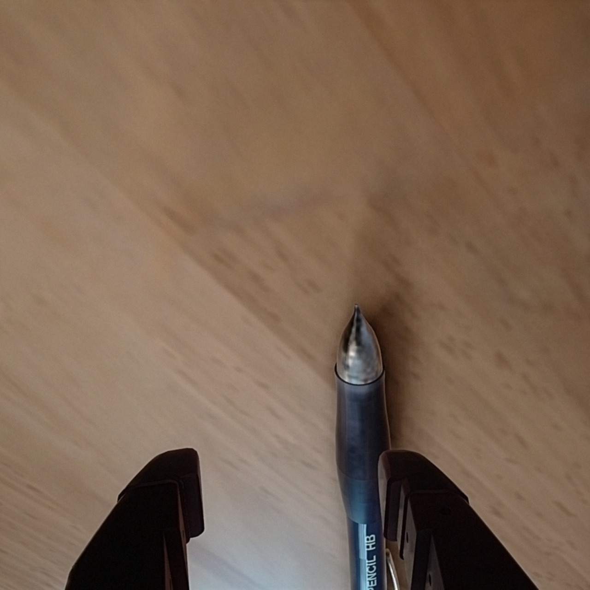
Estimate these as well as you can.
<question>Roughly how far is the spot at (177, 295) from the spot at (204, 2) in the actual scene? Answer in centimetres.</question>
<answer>5.8</answer>
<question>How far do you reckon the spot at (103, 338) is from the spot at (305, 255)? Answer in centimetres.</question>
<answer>5.0</answer>
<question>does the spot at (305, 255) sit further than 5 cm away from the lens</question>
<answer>yep</answer>
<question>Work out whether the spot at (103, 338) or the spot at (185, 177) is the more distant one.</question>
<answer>spot at (103, 338)</answer>
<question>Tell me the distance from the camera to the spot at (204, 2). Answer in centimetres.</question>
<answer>9.7</answer>
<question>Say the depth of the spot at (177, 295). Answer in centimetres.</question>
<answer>13.0</answer>
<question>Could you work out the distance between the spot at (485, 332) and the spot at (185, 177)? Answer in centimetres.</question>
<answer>7.1</answer>
